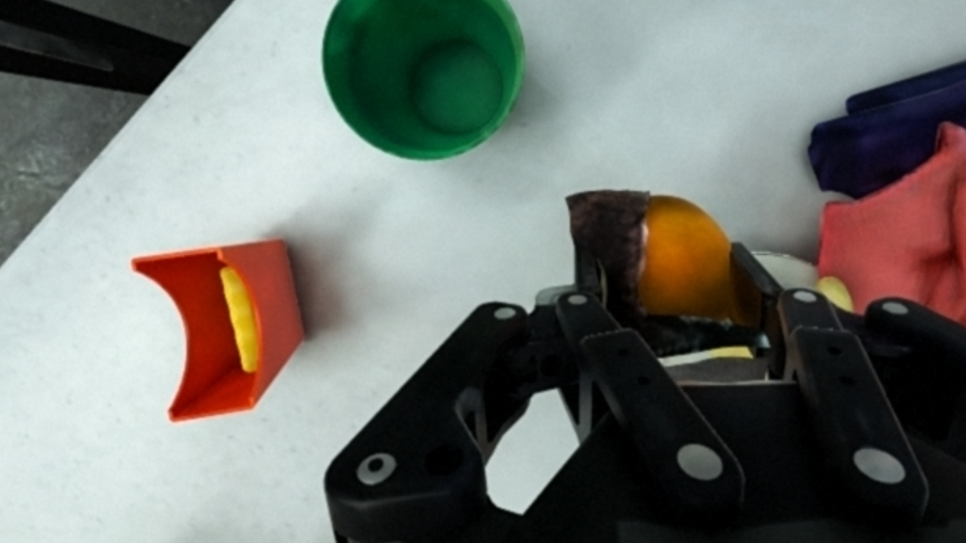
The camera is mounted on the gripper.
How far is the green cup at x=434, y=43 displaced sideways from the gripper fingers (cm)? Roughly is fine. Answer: Left by 10 cm
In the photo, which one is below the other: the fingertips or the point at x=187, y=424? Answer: The point at x=187, y=424
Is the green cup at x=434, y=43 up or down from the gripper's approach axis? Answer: Up
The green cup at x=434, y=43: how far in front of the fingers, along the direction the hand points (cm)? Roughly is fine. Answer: 12 cm
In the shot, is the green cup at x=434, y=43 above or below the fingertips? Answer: Above
